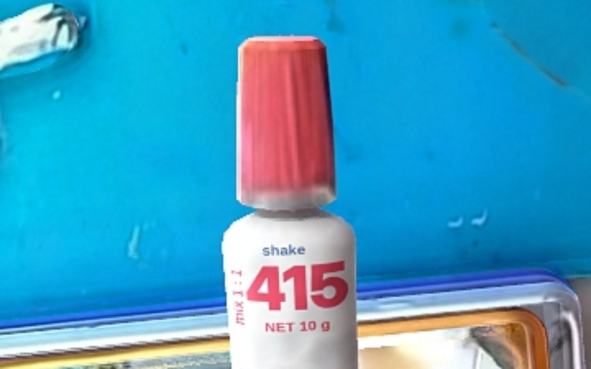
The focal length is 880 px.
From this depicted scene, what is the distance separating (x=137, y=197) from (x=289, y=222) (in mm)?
88

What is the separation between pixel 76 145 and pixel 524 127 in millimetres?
87

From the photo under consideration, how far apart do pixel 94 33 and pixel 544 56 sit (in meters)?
0.086

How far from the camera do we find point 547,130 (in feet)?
0.550

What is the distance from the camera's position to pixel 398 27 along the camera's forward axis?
168mm

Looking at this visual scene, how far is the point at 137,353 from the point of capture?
164mm

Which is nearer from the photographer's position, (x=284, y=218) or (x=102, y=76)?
(x=284, y=218)

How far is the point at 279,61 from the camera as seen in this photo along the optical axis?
8.9 centimetres

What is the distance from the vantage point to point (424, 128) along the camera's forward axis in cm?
16.9

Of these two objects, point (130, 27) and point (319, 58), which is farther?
point (130, 27)

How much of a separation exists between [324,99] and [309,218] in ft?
0.041

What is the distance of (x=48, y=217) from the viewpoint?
177mm

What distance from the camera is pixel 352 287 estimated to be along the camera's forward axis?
0.095 metres

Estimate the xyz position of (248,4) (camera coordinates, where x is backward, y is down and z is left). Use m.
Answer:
(-0.170, -0.034, 0.009)

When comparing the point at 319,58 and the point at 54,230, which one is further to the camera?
the point at 54,230

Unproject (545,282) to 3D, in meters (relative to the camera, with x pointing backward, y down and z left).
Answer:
(-0.159, 0.018, -0.046)

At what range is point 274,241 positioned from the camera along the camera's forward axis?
92 millimetres

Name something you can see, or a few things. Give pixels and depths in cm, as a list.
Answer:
- white cable [48,43]: 16.8 cm
